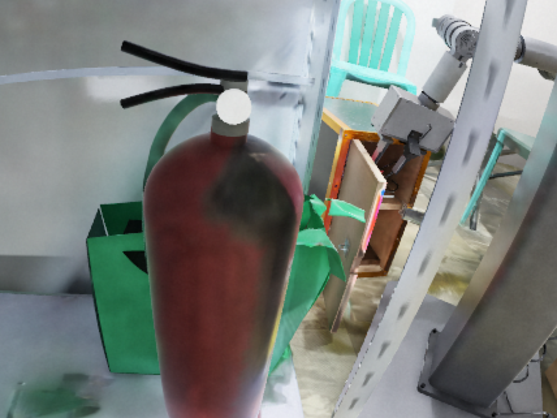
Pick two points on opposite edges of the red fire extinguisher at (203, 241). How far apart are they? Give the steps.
Physical span ≈ 14.4 cm
Opposite edges: (145, 250), (299, 227)
Span in pixels = sqrt((299 - 145)^2 + (250 - 227)^2) = 156 px
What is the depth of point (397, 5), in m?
1.497
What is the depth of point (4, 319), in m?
0.706
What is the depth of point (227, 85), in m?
0.291
